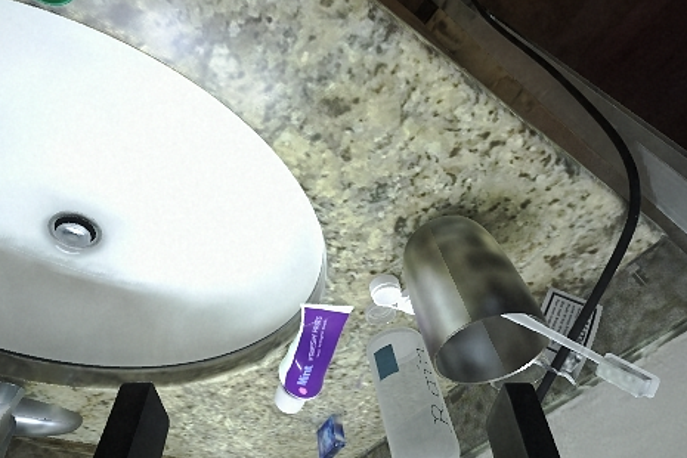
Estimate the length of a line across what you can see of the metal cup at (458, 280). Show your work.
Physical span: about 12.7 cm
Edges: (429, 221), (506, 376)
Span in pixels = sqrt((506 - 429)^2 + (376 - 221)^2) = 173 px
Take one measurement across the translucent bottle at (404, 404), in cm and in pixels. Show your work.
Physical span: about 5.6 cm
Edges: (381, 411), (442, 395)
Span in pixels = sqrt((442 - 381)^2 + (411 - 395)^2) = 63 px
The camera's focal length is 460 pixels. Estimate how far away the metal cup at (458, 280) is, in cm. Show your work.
Depth = focal length * physical span / span in pixels = 460 * 12.7 / 173 = 33.8 cm
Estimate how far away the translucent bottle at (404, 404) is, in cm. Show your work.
Depth = focal length * physical span / span in pixels = 460 * 5.6 / 63 = 40.9 cm
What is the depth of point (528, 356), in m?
0.328
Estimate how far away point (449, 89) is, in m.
0.299
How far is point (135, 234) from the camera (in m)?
0.537
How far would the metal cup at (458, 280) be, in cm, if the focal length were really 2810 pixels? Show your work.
Depth = focal length * physical span / span in pixels = 2810 * 12.7 / 173 = 206.3 cm
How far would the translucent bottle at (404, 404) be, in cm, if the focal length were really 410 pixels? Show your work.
Depth = focal length * physical span / span in pixels = 410 * 5.6 / 63 = 36.4 cm
